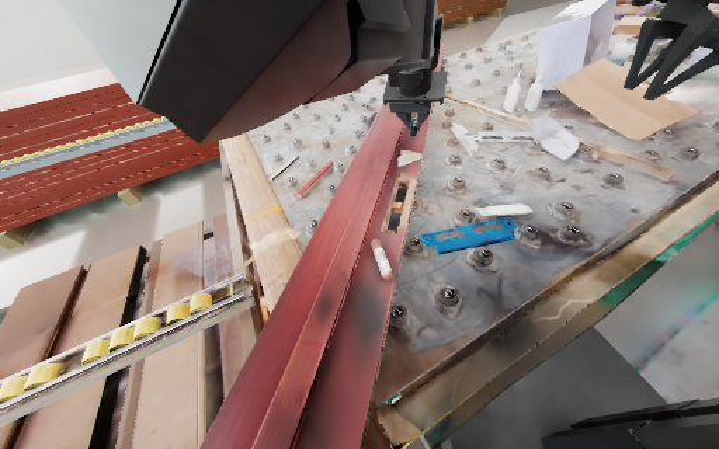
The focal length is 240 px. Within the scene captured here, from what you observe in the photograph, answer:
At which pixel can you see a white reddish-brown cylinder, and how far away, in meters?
[388,271], 0.283 meters

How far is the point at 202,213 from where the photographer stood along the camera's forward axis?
1900 millimetres

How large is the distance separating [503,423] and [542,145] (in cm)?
74.7

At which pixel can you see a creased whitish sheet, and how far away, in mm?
(568, 142), 473 mm

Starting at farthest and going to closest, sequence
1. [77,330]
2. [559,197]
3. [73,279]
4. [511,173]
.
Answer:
1. [73,279]
2. [77,330]
3. [511,173]
4. [559,197]

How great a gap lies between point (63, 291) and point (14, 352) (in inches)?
11.03

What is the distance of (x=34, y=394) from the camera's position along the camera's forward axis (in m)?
0.295

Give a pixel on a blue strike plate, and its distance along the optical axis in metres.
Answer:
(500, 237), 0.354 metres

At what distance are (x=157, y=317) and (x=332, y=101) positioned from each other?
29.25 inches

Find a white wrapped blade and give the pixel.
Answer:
[489,212]

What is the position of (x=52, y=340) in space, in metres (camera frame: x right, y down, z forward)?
(-1.296, 0.489, 1.023)

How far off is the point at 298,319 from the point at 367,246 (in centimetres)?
12.3

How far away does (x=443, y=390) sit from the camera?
0.250m

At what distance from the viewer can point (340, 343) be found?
0.809 ft

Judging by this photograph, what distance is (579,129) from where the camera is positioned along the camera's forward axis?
1.723 ft

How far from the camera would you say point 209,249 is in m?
1.630

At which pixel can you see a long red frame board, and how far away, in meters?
[320, 351], 0.234 meters

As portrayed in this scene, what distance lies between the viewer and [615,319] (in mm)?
1043

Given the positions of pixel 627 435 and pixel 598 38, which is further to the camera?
pixel 598 38

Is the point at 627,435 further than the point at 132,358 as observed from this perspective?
Yes

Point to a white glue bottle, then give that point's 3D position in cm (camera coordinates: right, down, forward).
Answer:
(532,105), at (42.4, -29.0, 59.3)

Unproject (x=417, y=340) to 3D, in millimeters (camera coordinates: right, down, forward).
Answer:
(66, 132, 276)

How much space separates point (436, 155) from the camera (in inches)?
20.70
